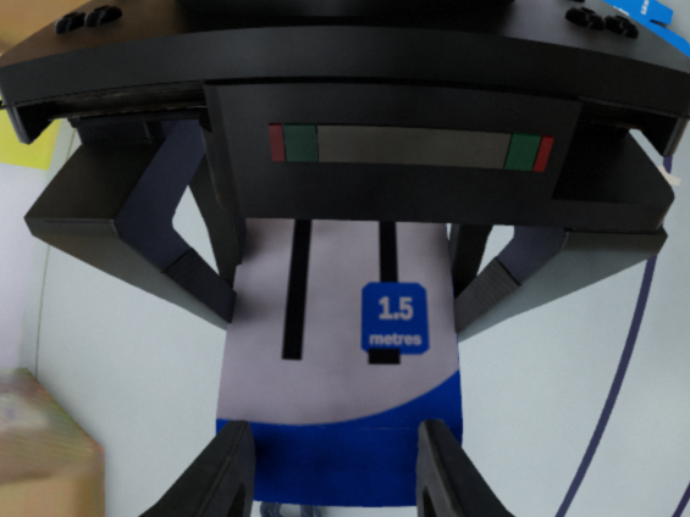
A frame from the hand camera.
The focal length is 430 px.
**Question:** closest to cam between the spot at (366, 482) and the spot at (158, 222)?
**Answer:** spot at (158, 222)

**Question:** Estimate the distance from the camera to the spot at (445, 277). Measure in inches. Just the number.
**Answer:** 4.8

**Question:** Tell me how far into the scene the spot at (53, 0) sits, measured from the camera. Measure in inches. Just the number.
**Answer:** 8.4

